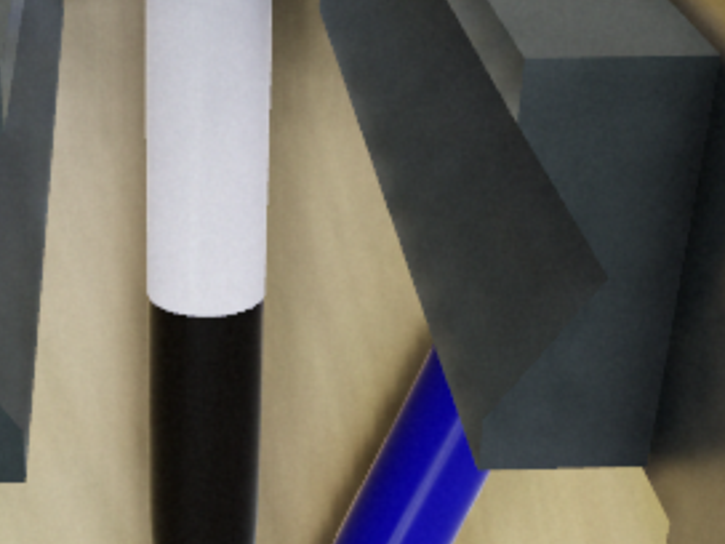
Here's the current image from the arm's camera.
Between the white pen at pixel x=222, y=102 and the spot at x=483, y=526, which is nearer the lens?
Answer: The white pen at pixel x=222, y=102
Depth comparison between the spot at x=539, y=57 and the spot at x=54, y=28: which is farther?
Answer: The spot at x=54, y=28
Compute the depth of the spot at x=339, y=452 in camera coordinates.
Answer: 5.7 inches
Between the spot at x=633, y=25 and the spot at x=243, y=369, which is further from where the shot was taken?
Answer: The spot at x=243, y=369
How far is the spot at x=102, y=433 from me, looking through this camera?
Answer: 5.4 inches
